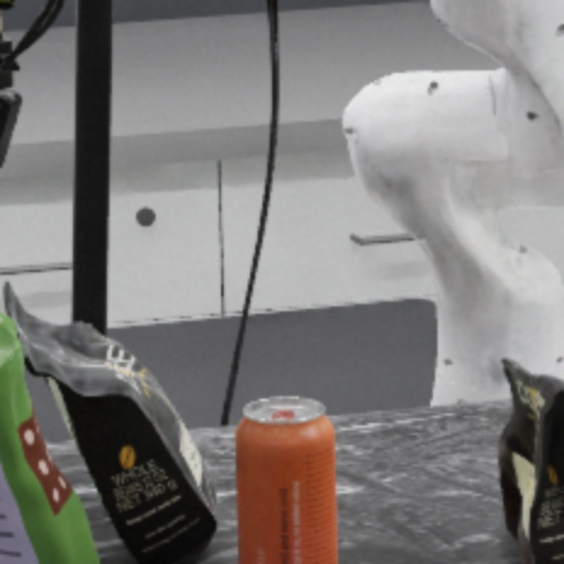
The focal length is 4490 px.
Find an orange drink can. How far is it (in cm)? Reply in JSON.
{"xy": [288, 502], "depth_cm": 294.9}
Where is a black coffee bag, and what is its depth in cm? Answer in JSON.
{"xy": [117, 455], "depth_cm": 310.3}
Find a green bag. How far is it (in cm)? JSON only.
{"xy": [52, 538], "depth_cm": 307.4}
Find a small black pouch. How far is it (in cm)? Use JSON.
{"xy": [531, 489], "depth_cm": 312.0}
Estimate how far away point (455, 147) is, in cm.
359.2
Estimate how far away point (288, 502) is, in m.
2.949
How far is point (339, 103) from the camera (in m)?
5.095
